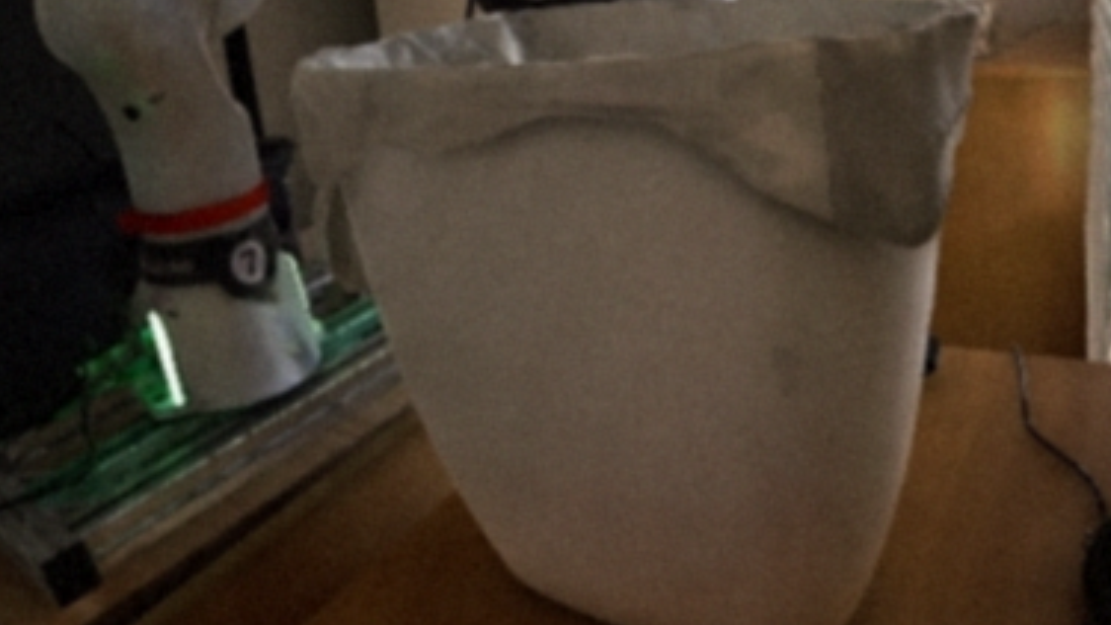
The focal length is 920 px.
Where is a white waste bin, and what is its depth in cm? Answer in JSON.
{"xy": [591, 306], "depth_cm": 32.5}
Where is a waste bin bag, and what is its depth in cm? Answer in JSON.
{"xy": [777, 111], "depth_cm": 26.2}
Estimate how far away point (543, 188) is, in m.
0.310
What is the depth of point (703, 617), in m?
0.396
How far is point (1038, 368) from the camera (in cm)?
64.6
